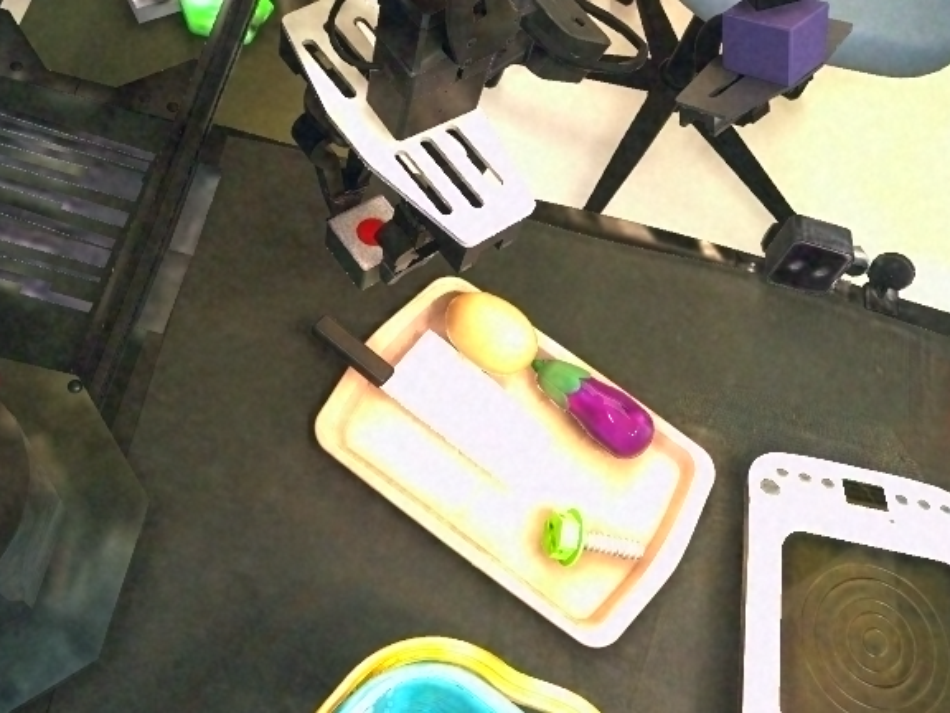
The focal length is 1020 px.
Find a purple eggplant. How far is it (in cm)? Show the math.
Location: (609, 431)
Edges: (544, 362), (648, 448)
Apparent size = sqrt((648 - 544)^2 + (448 - 362)^2) = 135 px
True size ≈ 8.2 cm
Distance from the camera = focal length * true size / apparent size = 1020 * 8.2 / 135 = 62.0 cm
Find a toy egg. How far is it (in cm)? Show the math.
Location: (493, 347)
Edges: (455, 297), (526, 367)
Apparent size = sqrt((526 - 455)^2 + (367 - 297)^2) = 100 px
True size ≈ 6.2 cm
Distance from the camera = focal length * true size / apparent size = 1020 * 6.2 / 100 = 63.2 cm
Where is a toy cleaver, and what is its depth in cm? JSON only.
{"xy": [446, 378], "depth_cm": 63.0}
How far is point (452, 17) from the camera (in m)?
0.383
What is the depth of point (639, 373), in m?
0.668
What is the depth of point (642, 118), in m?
1.592
